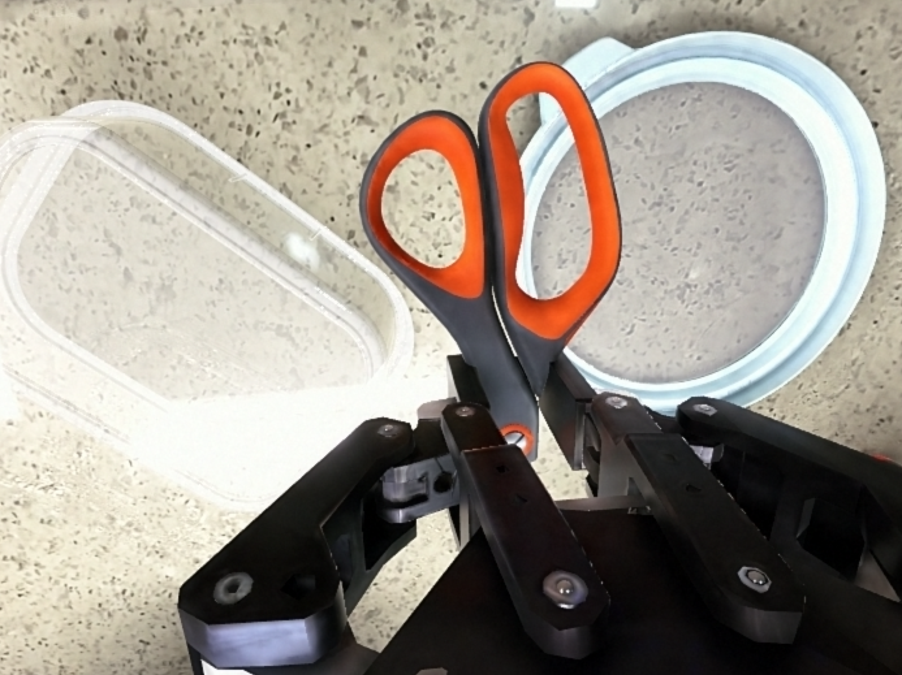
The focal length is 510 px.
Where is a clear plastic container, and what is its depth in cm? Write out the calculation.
Position in the image: (182, 359)
Edge pixels: (95, 439), (249, 170)
Span in the image = √((249 − 95)² + (439 − 170)²) = 310 px
Real span ≈ 13.3 cm
Depth = focal length × real span ÷ span in the image = 510 × 13.3 ÷ 310 = 21.9 cm
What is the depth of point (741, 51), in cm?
23.3
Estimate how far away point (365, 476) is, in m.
0.101
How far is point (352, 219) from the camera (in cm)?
25.0
